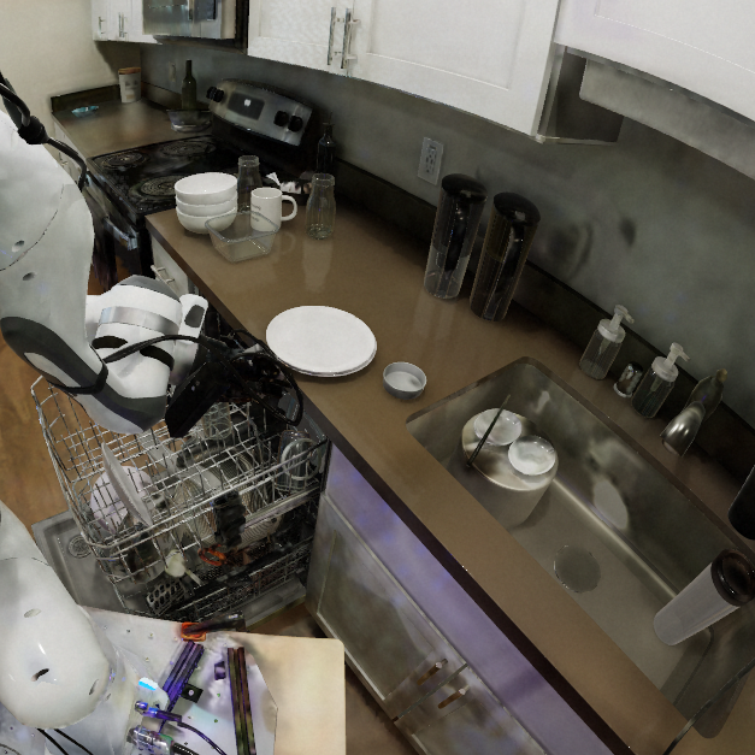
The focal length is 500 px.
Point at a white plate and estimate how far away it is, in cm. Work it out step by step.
Position in the image: (343, 335)
Edges: (266, 339), (374, 339)
Size in pixels = 374 - 266 = 108 px
True size: about 20.0 cm
Depth = focal length * true size / size in pixels = 500 * 20.0 / 108 = 92.6 cm
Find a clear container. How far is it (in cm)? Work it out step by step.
Position in the image: (248, 230)
Edges: (213, 243), (278, 226)
Size in pixels = sqrt((278 - 213)^2 + (243 - 226)^2) = 67 px
True size: about 16.2 cm
Depth = focal length * true size / size in pixels = 500 * 16.2 / 67 = 120.9 cm
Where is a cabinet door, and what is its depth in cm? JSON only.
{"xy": [366, 626], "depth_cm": 103.0}
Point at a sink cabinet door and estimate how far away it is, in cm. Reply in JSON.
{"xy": [473, 725], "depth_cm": 76.7}
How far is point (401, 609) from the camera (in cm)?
83.3
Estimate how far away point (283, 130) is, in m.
1.527
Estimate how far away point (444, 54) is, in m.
0.695
